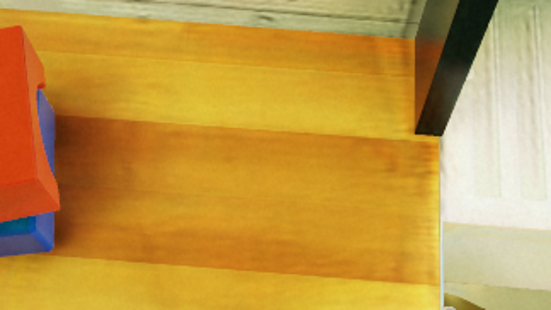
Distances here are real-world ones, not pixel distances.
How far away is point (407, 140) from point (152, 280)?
11.7cm

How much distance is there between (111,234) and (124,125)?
47mm

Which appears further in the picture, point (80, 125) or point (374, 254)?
point (80, 125)

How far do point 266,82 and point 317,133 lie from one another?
0.032 m

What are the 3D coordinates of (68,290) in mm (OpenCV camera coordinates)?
(-78, 51, 291)

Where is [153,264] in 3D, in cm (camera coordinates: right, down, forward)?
(-4.7, 4.2, 29.5)

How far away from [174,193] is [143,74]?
0.056m

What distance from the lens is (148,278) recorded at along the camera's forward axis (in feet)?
0.961

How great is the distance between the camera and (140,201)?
0.305m

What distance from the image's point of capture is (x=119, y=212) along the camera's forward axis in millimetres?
303

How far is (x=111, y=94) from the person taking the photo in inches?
12.75

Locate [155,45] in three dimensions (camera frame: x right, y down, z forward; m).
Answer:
(-0.052, -0.048, 0.333)

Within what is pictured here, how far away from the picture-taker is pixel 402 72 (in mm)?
328

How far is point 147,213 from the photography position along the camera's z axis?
30.3 centimetres

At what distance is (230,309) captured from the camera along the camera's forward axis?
0.946 feet

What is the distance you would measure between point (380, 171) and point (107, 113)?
0.378 ft

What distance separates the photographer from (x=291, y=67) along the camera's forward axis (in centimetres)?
32.9

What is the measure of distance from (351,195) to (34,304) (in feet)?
0.421

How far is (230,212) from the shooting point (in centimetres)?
30.3
